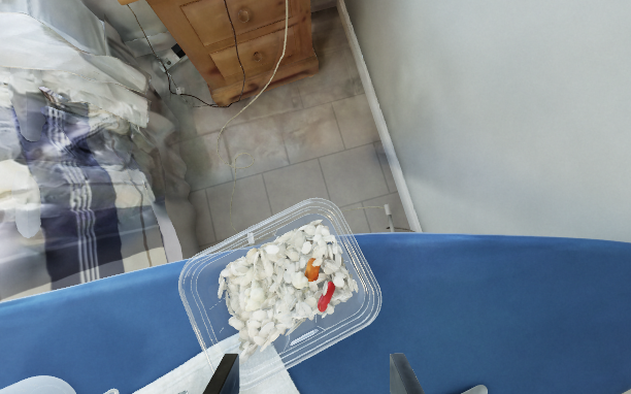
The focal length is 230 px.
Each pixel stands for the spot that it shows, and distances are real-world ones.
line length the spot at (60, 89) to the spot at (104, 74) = 13.1 centimetres
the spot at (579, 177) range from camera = 41.0 centimetres
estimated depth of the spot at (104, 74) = 75.6 centimetres
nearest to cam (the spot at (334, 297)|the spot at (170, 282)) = the spot at (334, 297)
